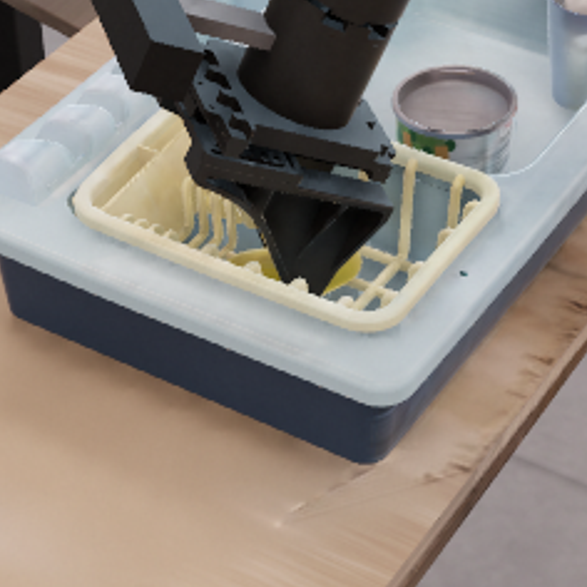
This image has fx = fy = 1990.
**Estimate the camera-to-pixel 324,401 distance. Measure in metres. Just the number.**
0.944

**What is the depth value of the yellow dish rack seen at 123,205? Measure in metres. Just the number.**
0.986

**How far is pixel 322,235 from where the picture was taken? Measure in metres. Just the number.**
0.948

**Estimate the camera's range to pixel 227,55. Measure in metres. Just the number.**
0.928

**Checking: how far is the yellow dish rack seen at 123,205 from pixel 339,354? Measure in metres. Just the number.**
0.153

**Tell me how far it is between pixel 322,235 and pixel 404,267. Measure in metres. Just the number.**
0.086

